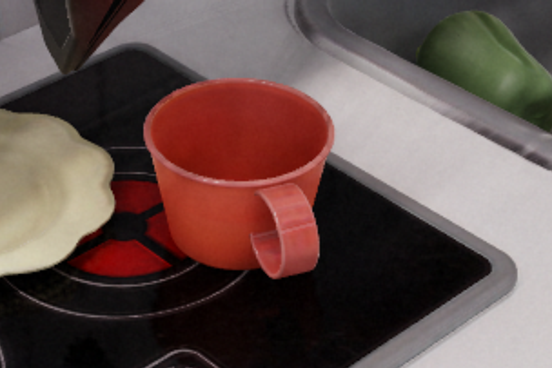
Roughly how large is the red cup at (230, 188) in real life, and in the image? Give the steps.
True size ≈ 6.4 cm
Edge pixels: (220, 267), (246, 77)
Size in pixels = √((246 - 220)² + (267 - 77)²) = 192 px
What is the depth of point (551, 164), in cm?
52.8
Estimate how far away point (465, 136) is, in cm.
54.5
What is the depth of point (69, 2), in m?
0.405
